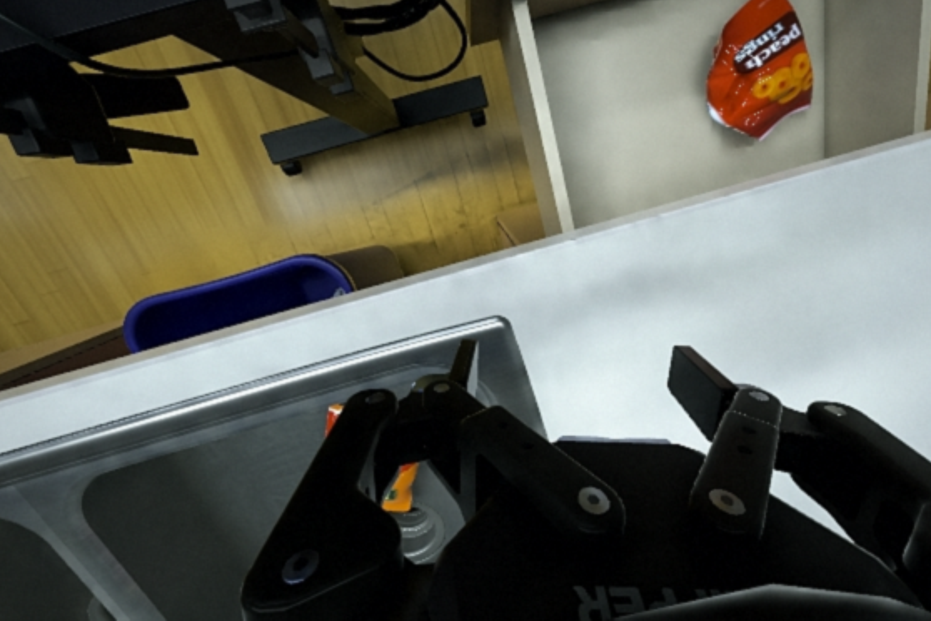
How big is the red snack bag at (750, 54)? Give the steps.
Actual span ≈ 12.9 cm
Opposite edges: (728, 21), (790, 114)
Span in the image = √((790 - 728)² + (114 - 21)²) = 112 px
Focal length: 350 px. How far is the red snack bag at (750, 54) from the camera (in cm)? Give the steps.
Depth = focal length · actual span / span in the image = 350 · 12.9 / 112 = 40.3 cm
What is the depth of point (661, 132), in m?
0.417
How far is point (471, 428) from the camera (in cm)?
8.6
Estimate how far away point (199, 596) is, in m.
0.376
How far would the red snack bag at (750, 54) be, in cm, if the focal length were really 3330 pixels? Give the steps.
Depth = focal length · actual span / span in the image = 3330 · 12.9 / 112 = 383.5 cm
